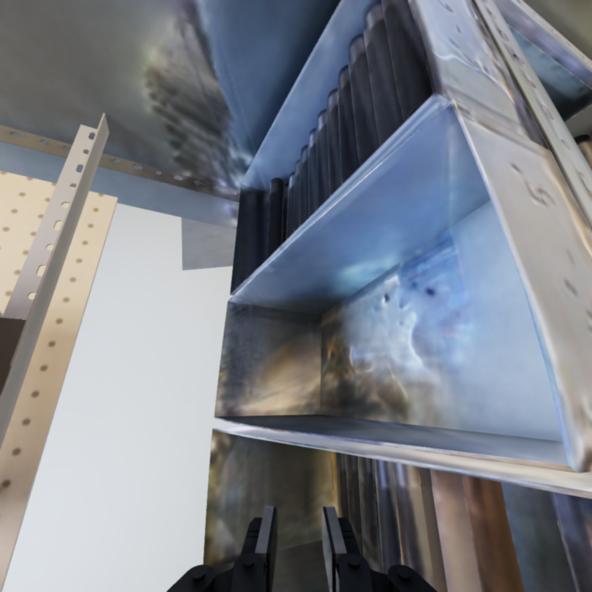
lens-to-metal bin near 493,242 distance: 0.16 m.
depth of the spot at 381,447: 0.13 m.
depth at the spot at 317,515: 0.30 m.
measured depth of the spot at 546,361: 0.08 m.
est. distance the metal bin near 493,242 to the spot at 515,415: 0.09 m.
